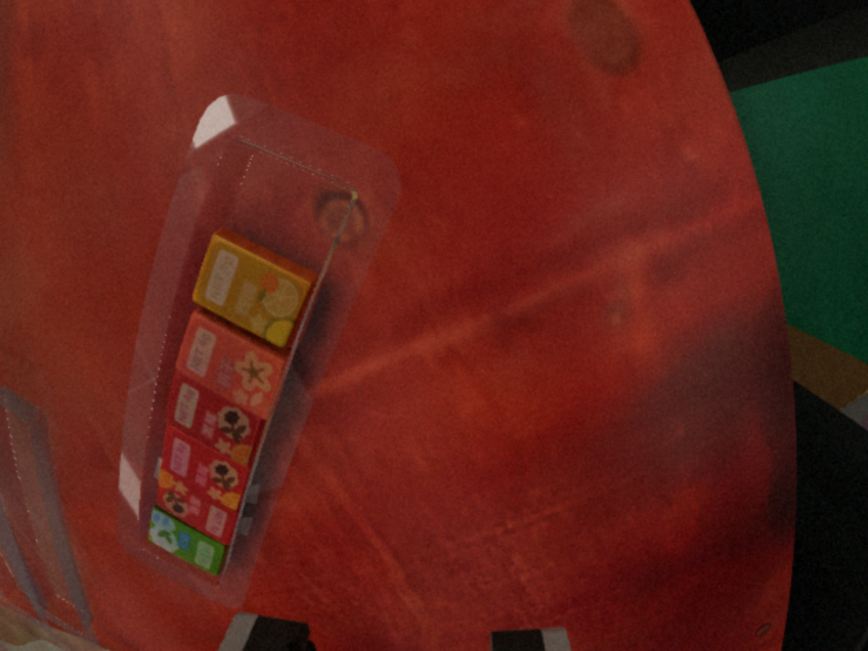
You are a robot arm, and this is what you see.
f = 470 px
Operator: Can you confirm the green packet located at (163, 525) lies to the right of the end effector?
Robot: No
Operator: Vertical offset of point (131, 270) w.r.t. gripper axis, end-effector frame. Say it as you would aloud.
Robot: Up: seven centimetres
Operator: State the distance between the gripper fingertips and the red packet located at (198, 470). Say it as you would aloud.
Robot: Seven centimetres
